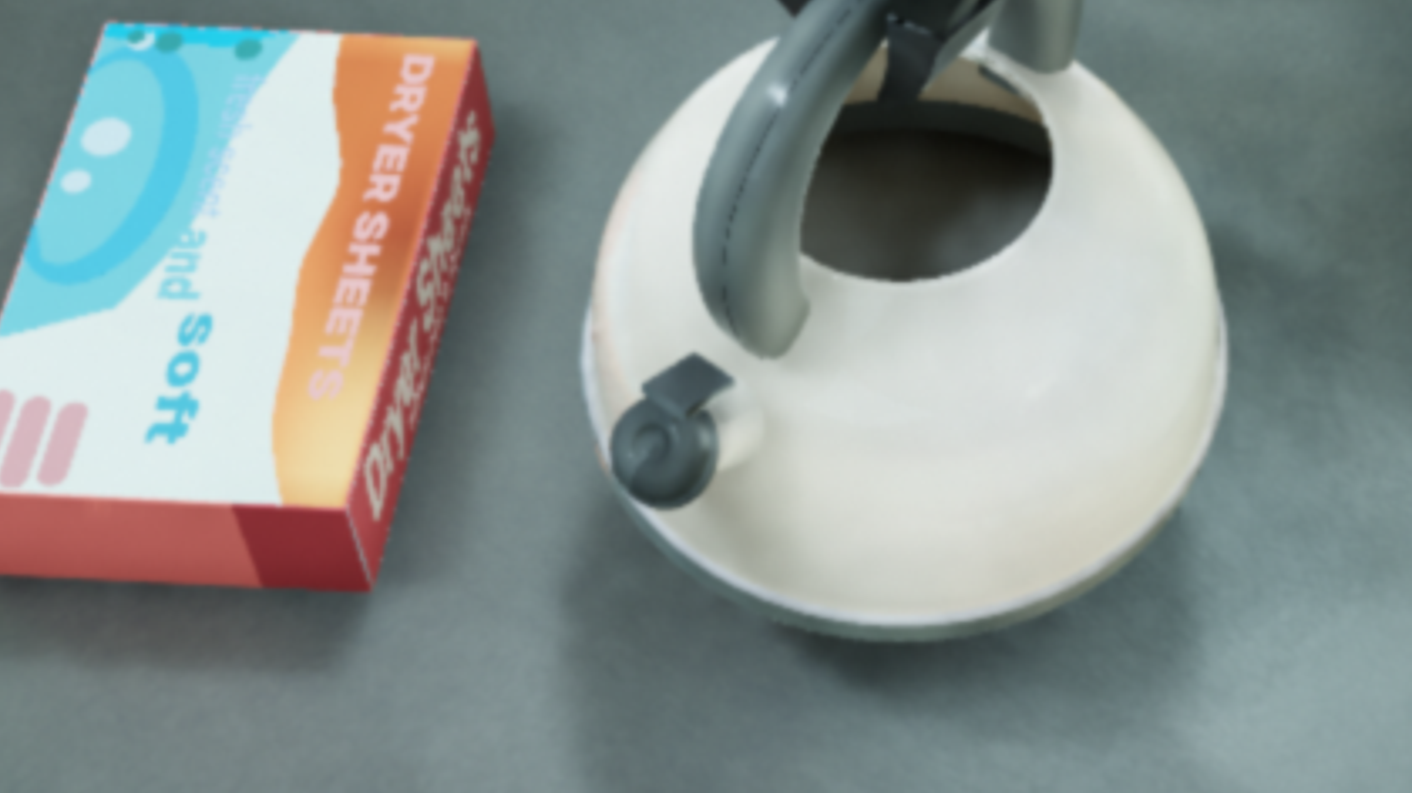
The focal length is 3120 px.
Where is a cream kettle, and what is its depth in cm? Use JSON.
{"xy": [761, 290], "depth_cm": 52.5}
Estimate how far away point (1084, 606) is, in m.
0.637
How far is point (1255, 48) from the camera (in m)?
0.716
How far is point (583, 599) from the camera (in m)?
0.637
